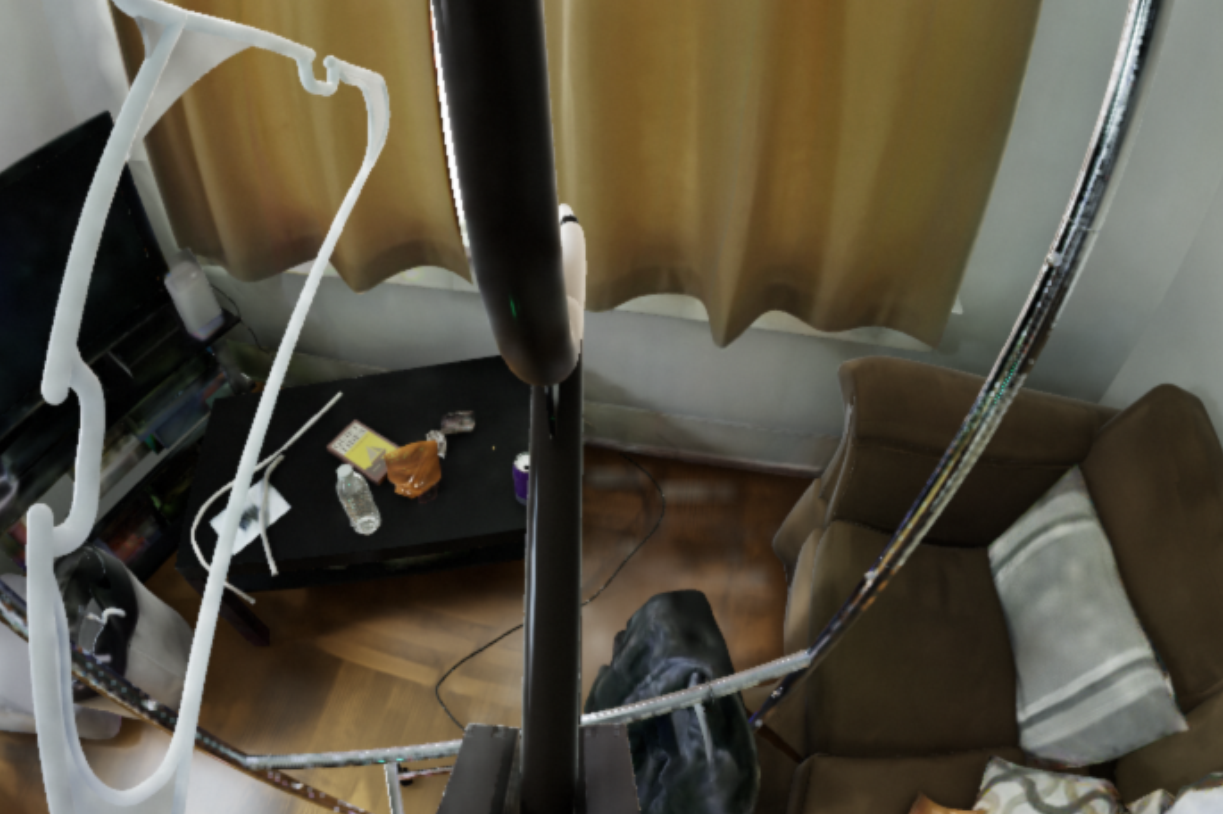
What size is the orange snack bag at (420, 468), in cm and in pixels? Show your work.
True span ≈ 11.7 cm
Edge pixels: (387, 475), (439, 465)
Span in the image = sqrt((439 - 387)^2 + (475 - 465)^2) = 53 px
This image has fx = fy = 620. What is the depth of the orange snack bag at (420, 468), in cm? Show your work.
Depth = focal length * true span / span in the image = 620 * 11.7 / 53 = 136.9 cm
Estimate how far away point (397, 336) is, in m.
1.90
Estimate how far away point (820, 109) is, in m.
1.03
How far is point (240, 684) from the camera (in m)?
1.32
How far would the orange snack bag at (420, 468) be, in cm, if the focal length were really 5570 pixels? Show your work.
Depth = focal length * true span / span in the image = 5570 * 11.7 / 53 = 1229.6 cm
